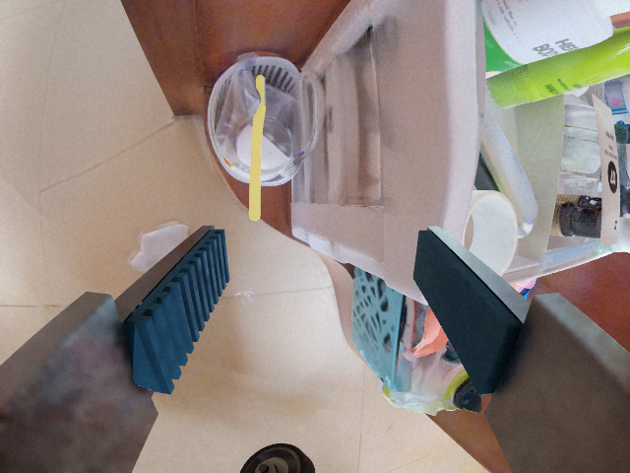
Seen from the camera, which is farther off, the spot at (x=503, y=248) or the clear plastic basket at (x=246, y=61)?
the clear plastic basket at (x=246, y=61)
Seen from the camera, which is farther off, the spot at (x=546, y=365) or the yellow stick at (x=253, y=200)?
the yellow stick at (x=253, y=200)
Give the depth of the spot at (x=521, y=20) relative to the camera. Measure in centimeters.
7.6 cm
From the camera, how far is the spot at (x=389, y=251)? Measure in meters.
0.156 m
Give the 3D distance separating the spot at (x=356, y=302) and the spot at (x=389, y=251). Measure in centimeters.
25.4 cm
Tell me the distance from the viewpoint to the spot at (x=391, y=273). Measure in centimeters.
15.5 cm
